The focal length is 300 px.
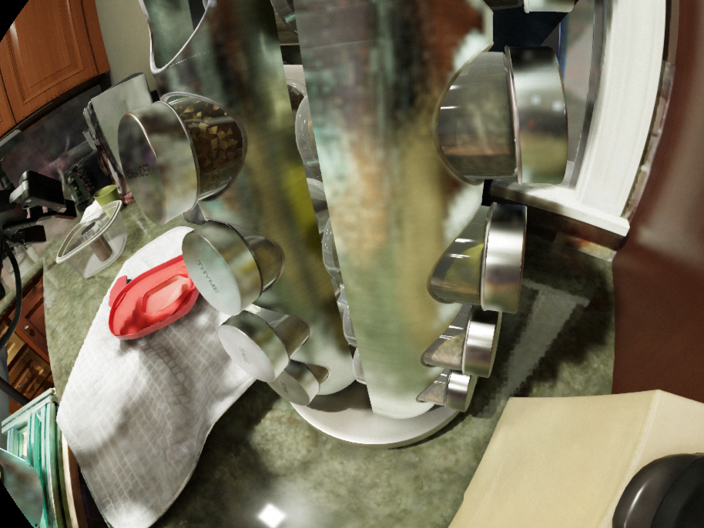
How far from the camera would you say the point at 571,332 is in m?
0.256

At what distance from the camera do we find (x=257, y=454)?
0.222m

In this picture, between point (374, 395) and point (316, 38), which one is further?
point (374, 395)

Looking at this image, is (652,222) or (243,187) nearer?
(243,187)

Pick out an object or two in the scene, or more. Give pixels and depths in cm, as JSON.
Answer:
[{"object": "clear plastic tub", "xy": [103, 246], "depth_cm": 46.1}, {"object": "red lid", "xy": [132, 304], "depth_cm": 35.8}]

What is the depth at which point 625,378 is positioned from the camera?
0.176m

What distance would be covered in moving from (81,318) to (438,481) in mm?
619

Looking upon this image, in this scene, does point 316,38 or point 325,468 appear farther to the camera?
point 325,468

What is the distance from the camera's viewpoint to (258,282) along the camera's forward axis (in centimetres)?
12.4

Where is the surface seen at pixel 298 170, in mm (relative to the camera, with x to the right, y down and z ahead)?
(-22, -38, 116)

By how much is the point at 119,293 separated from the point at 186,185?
430 mm

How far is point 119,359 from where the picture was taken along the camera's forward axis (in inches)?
11.36

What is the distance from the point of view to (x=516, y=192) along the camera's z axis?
32.7cm

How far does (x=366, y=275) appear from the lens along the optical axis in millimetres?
105

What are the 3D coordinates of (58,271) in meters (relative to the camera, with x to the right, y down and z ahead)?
(-0.823, 0.023, 0.538)

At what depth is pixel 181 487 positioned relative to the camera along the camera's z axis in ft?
0.598

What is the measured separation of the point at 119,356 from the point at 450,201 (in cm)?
42.0
